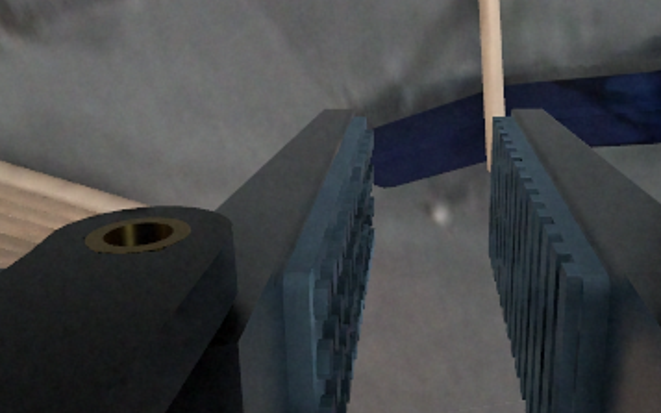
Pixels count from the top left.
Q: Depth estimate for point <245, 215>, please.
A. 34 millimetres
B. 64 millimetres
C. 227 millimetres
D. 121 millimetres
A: B
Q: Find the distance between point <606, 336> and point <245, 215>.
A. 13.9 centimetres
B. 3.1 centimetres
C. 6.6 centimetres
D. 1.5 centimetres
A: B
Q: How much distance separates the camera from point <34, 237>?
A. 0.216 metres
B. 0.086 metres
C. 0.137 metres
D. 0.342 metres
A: A
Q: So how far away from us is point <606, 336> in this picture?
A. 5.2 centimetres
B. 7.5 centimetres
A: A
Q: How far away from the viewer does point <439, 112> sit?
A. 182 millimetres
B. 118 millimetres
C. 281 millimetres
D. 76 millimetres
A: A
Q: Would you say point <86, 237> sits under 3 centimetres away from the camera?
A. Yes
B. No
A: B
